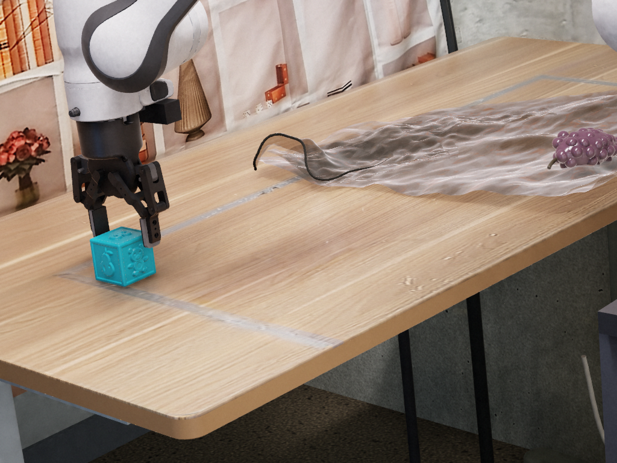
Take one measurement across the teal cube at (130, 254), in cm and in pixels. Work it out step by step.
Physical span ≈ 7.5 cm
Opposite edges: (92, 261), (153, 251)
Span in the image = √((153 − 92)² + (261 − 251)²) = 62 px
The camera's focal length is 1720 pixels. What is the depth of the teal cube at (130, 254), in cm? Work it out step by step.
Distance = focal length × physical span ÷ span in the image = 1720 × 7.5 ÷ 62 = 208.1 cm
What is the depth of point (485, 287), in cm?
202.3
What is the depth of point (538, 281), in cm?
330.8
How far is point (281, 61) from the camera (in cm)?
277.7
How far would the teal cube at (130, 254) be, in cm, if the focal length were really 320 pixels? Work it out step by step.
Distance = focal length × physical span ÷ span in the image = 320 × 7.5 ÷ 62 = 38.7 cm
